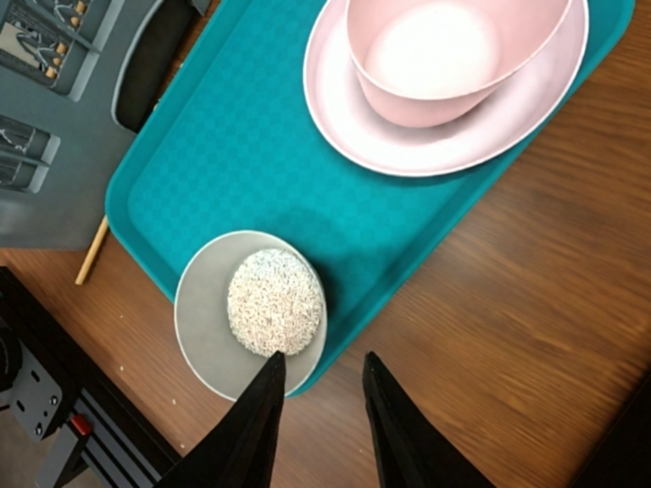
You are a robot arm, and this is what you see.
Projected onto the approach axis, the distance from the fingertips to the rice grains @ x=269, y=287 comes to 82 mm.
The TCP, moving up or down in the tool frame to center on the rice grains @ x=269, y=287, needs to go 14 mm down.
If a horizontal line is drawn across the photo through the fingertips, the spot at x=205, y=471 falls below it.
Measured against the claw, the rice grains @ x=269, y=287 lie left.
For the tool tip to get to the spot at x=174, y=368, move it 164 mm to the left, 122 mm down and 91 mm forward.
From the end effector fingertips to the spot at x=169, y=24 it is 365 mm.
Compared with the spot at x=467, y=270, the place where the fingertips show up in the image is lower.
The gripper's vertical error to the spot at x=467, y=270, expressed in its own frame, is 6 mm up.
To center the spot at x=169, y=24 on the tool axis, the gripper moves 171 mm to the left and 234 mm up.
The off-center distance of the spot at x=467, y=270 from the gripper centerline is 113 mm to the right.
